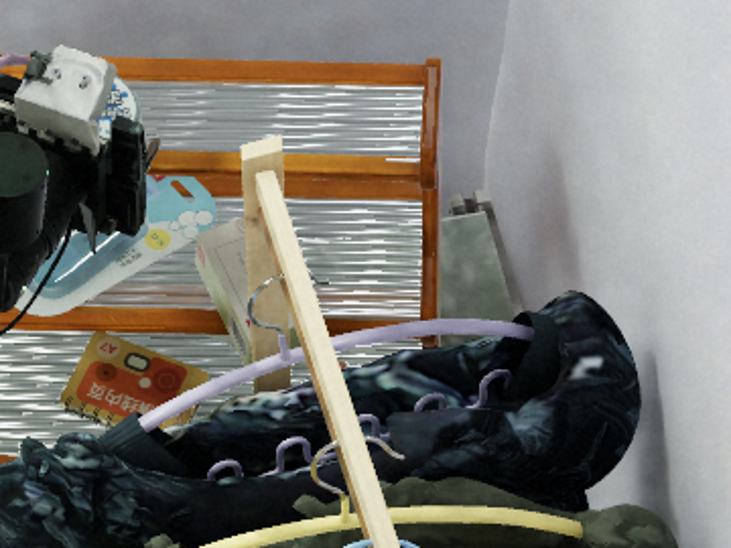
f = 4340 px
[request] please estimate depth for the lilac hanger at (175, 404)
[metres] Leave out the unit.
[reply] 2.74
[request] The yellow hanger at (289, 532) — depth? [metres] Leave out the unit.
[reply] 2.67
[request] How far is the wooden clothes rack at (258, 161) from me, looking through this camera? [metres] Leave out the unit.
[reply] 2.69
[request] How far is the yellow hanger at (289, 532) located from the point at (622, 272)? [metres] Leave out the unit.
[reply] 0.40
[request] Could you check if the point at (405, 477) is closer to the camera than 1 meter?
[reply] nope
[request] distance the wooden clothes rack at (258, 161) and the lilac hanger at (175, 404)
[metres] Leave out the unit.
[reply] 0.17
[request] How distant is the point at (541, 114) from the point at (269, 486)? [metres] Leave out the unit.
[reply] 0.56
